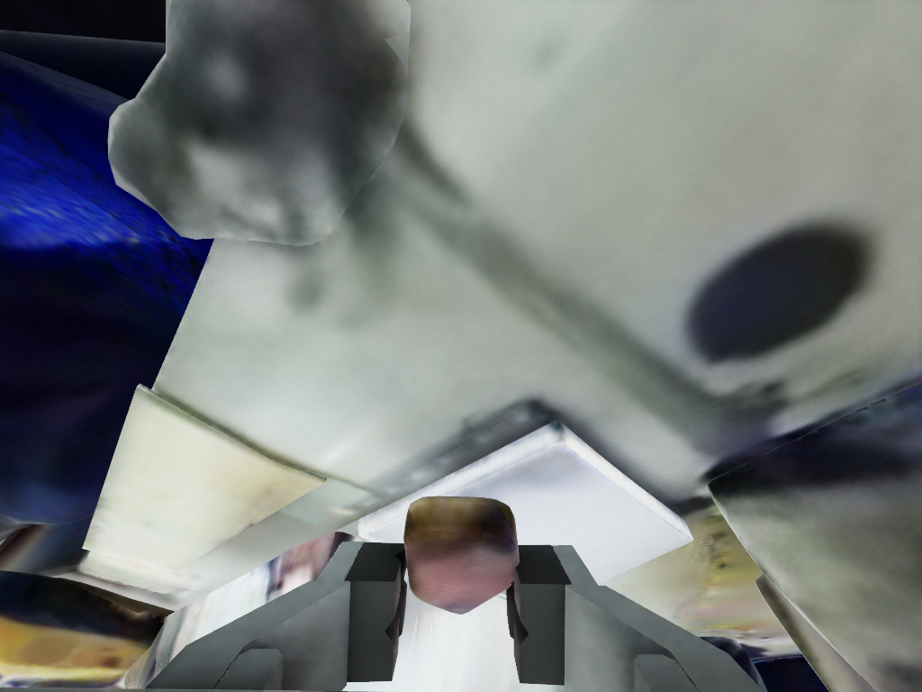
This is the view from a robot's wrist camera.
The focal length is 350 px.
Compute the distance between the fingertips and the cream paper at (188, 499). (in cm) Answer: 10.4 centimeters.
